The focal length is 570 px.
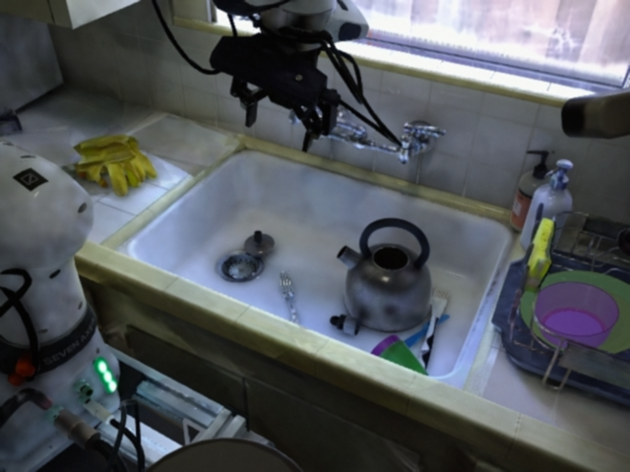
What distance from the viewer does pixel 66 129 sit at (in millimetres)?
1501

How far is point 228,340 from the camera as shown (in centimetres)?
104.2

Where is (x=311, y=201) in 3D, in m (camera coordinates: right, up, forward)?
(-0.009, 0.088, 1.444)

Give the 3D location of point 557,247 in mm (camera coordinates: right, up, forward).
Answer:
(493, -23, 1163)

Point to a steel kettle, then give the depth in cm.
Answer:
(371, 292), 116.5 cm

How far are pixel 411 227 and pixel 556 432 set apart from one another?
449mm

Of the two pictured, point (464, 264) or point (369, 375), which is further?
point (464, 264)

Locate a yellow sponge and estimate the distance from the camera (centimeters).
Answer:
(536, 269), 88.4 centimeters

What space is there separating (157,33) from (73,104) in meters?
0.362

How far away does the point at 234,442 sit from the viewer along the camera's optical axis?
0.327 ft

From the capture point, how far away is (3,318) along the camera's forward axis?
0.670m

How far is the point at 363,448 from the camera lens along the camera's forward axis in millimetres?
1026

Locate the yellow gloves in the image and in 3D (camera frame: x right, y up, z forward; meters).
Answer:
[110, 147], at (-0.480, 0.207, 1.345)

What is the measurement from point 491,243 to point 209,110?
2.585 ft

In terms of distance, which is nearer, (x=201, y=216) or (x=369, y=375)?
(x=369, y=375)

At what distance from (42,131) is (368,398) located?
3.663ft

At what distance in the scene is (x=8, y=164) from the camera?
0.555 m

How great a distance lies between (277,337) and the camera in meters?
0.956

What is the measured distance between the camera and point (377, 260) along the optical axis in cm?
132.6

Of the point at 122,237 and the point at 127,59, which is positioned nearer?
the point at 122,237
